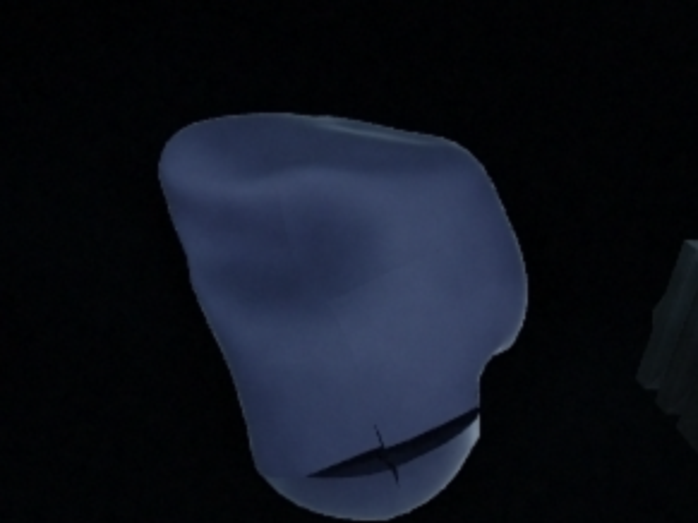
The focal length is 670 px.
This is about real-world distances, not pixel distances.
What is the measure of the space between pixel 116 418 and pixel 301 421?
0.091 metres

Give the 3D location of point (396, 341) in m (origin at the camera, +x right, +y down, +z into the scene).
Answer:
(0.013, 0.024, 0.203)

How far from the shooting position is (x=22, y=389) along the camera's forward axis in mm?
249

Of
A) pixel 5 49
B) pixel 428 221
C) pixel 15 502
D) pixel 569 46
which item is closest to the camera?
pixel 428 221

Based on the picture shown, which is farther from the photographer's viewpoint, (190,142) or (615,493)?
(615,493)

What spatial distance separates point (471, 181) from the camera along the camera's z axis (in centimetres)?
21.3

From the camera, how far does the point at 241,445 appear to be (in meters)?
0.260

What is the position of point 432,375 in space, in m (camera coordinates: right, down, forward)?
(0.024, 0.035, 0.209)

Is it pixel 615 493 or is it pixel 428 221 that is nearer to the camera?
pixel 428 221

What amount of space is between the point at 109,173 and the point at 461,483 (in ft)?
0.641

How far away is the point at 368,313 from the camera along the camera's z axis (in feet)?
0.666

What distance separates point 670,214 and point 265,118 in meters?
0.186

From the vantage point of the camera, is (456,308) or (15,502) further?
(15,502)

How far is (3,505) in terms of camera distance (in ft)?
0.769

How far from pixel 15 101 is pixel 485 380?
0.236 m

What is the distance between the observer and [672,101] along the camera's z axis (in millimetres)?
344

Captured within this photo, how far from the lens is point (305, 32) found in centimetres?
33.5

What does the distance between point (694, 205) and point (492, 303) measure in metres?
0.155

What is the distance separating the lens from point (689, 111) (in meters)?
0.342

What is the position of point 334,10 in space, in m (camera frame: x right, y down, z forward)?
(-0.009, -0.124, 0.343)

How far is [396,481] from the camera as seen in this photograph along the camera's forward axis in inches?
8.41

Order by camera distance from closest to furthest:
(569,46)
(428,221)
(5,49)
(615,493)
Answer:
(428,221), (615,493), (5,49), (569,46)

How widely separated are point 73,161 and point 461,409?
19.3 cm
